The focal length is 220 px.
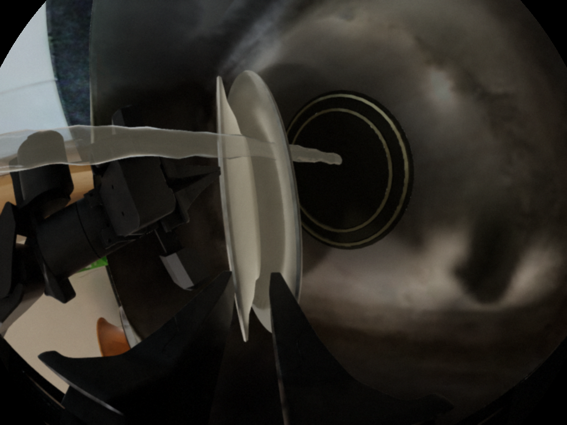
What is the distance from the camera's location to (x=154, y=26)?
113 mm

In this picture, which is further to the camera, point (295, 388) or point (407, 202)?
point (407, 202)

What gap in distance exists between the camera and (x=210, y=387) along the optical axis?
0.187ft

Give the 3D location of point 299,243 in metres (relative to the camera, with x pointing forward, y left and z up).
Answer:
(0.080, -0.006, -0.011)

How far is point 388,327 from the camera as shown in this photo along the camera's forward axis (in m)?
0.130

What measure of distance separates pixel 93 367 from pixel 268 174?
0.129 metres

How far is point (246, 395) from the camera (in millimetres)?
134

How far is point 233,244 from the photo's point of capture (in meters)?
0.076

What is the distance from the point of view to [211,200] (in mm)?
272

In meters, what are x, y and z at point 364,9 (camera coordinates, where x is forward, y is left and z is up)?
(0.093, -0.053, 0.133)

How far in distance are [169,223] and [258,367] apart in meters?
0.157

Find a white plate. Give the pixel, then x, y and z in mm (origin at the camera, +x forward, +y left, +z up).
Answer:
(237, 212), at (88, 19, 0)

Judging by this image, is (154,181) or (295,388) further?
(154,181)

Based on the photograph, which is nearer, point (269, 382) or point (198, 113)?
point (269, 382)

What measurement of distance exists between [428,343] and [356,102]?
165 mm

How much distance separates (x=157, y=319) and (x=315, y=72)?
0.299 m

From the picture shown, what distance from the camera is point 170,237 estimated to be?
0.626ft

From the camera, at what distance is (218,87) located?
0.293 feet
